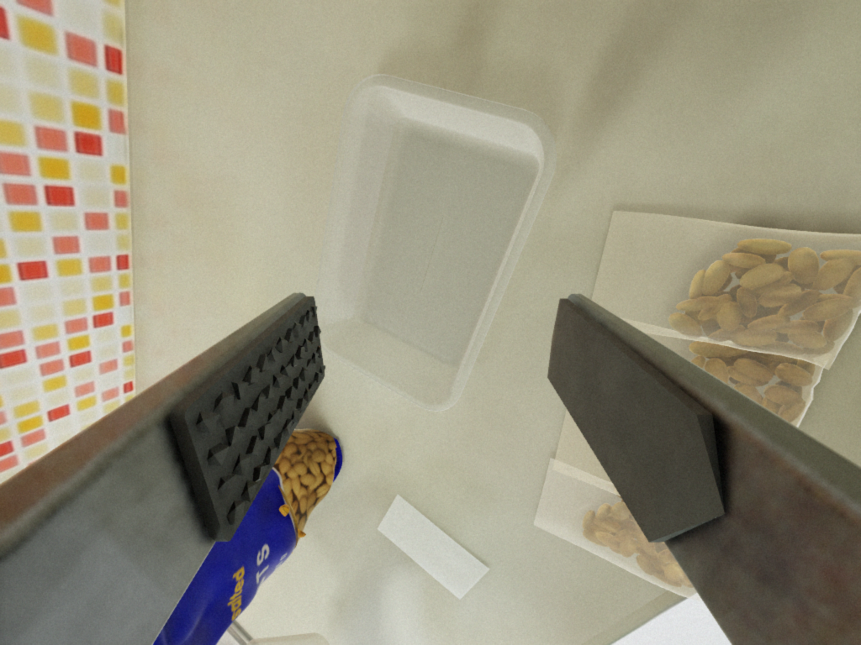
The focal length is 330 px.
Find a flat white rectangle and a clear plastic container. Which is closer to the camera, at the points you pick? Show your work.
Flat white rectangle: pixel (409, 532), depth ≈ 30.4 cm
Clear plastic container: pixel (400, 327), depth ≈ 24.5 cm
Comparison: 24.5 < 30.4
Closer: clear plastic container
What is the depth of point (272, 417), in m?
0.063
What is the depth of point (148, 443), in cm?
3.8
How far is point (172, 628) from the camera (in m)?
0.185
